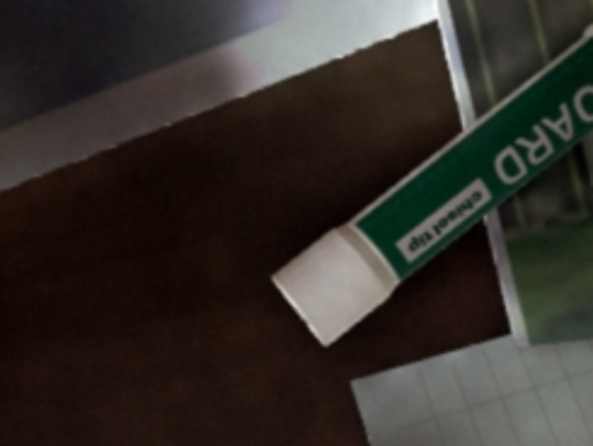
Tell me the distance between the point at 354,170 and the green white marker near 388,246.
A. 25mm B. 55mm C. 120mm
A. 25mm
How far is the point at 272,342 located from the point at 589,401?
A. 43mm B. 65mm
B. 65mm
Find out if the green white marker near 388,246 is farther than 60mm from the camera
A. Yes B. No
A. Yes
What's the range from the camera to the point at 354,170?
A. 20mm B. 82mm C. 41mm D. 164mm
D. 164mm
